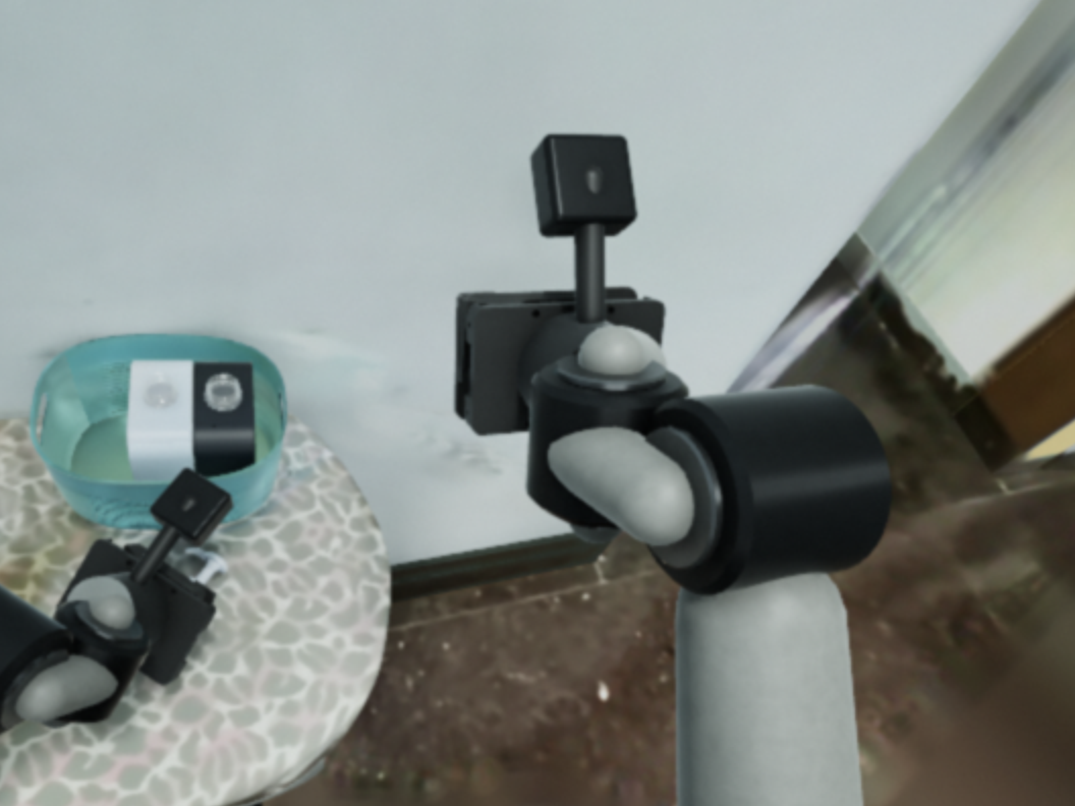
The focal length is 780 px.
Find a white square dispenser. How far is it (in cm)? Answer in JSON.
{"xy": [155, 434], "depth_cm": 63.3}
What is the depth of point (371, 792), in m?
1.224
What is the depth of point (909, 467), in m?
1.810
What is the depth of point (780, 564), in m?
0.234
